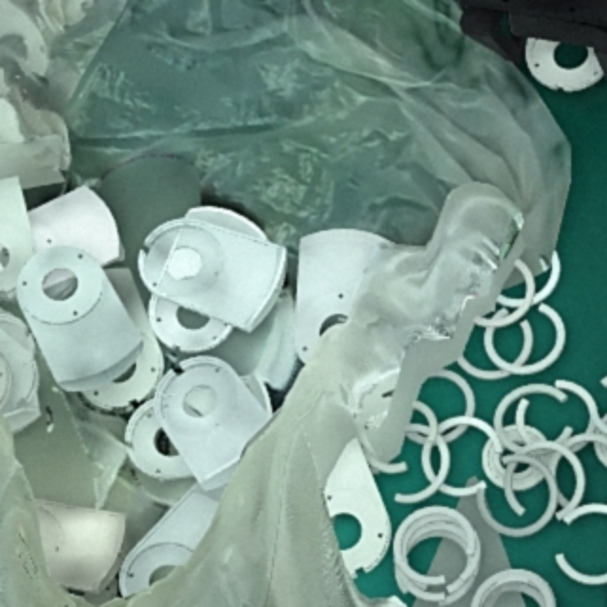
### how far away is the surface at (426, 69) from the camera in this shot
2.51 m

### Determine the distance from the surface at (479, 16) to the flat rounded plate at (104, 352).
0.30 m

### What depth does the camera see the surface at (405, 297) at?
2.44 m

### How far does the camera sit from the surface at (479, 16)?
2.45 m

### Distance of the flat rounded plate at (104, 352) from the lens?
2.47 m

